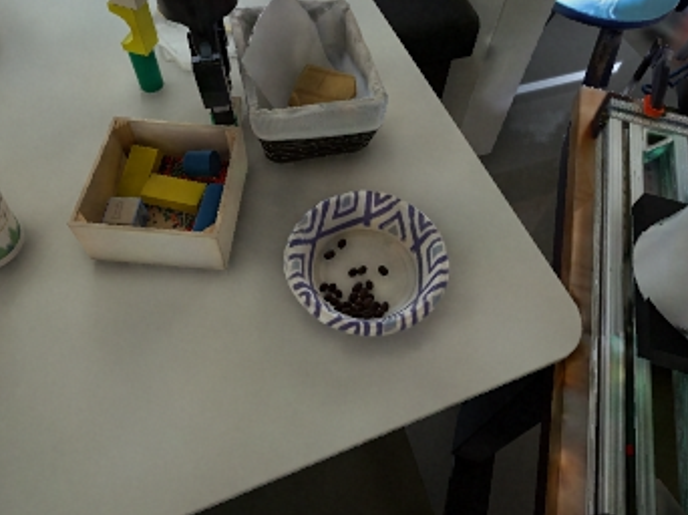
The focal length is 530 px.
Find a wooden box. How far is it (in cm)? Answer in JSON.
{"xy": [176, 242], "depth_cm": 47.3}
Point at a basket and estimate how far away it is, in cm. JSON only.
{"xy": [365, 113], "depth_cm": 53.4}
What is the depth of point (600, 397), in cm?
45.5
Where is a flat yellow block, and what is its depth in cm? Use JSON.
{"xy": [182, 196], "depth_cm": 53.2}
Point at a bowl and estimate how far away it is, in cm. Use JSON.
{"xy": [373, 230], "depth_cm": 54.3}
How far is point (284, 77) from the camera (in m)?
0.59
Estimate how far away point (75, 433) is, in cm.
42.3
